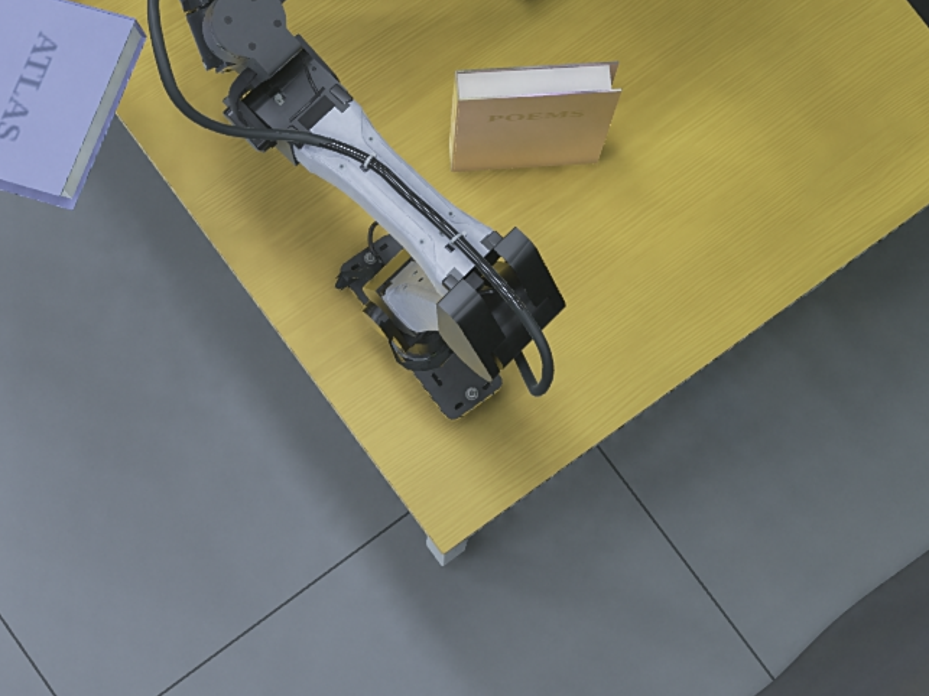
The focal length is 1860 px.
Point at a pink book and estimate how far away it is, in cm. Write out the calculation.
Location: (533, 133)
Opposite edges: (451, 121), (615, 112)
Apparent size = sqrt((615 - 451)^2 + (121 - 112)^2) = 164 px
Actual size ≈ 16.1 cm
Distance from the camera = focal length * actual size / apparent size = 1860 * 16.1 / 164 = 182.6 cm
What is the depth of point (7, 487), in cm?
258.1
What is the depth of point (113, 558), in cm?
257.3
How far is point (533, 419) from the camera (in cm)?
192.7
